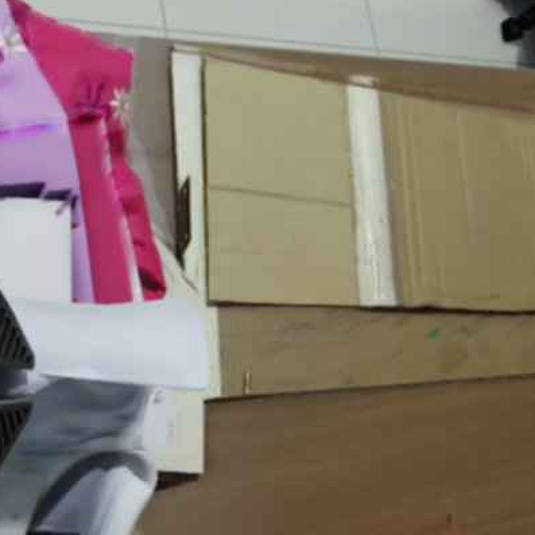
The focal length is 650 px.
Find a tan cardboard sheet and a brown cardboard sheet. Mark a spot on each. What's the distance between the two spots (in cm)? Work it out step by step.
Tan cardboard sheet: at (325, 150), depth ≈ 52.3 cm
Brown cardboard sheet: at (395, 334), depth ≈ 52.2 cm
Difference across the image ≈ 15.9 cm
Depth difference = 52.3 − 52.2 = 0.1 cm
Total distance = √(difference across the image² + depth difference²) = √(15.9² + 0.1²) = 15.9 cm
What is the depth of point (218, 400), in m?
0.447
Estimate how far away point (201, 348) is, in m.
0.234
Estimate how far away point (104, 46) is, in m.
0.425
